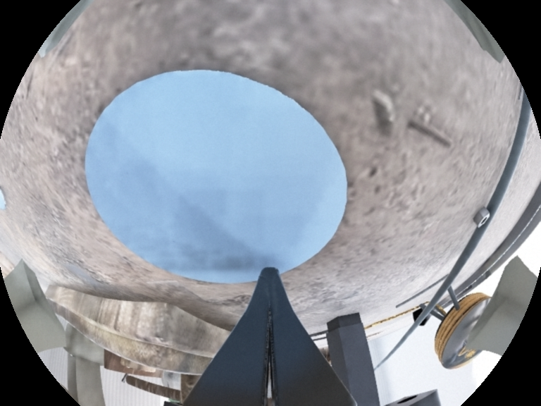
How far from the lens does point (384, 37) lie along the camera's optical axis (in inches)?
1.32

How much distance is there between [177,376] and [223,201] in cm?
114.8

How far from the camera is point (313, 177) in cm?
6.4

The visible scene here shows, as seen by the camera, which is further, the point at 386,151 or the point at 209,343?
the point at 209,343

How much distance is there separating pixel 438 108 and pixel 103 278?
0.264 metres

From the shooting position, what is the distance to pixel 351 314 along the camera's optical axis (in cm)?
24.0

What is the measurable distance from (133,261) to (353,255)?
14.4 cm

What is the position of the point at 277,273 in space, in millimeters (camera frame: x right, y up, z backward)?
(4, -34, -88)

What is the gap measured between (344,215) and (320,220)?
0.041 ft

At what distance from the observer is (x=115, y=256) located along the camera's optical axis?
9.7 cm

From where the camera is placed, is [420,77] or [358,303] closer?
[420,77]

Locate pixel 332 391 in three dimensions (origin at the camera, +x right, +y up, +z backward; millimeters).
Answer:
(15, -46, -29)

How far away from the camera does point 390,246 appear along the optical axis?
108 mm

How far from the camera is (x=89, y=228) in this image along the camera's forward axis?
78 millimetres

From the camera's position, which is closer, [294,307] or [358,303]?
[294,307]

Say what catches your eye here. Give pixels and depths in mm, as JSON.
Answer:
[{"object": "light blue round metal disc", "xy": [239, 145], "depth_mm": 55}]

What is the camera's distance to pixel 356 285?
150mm

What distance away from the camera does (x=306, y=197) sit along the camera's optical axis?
7.0cm
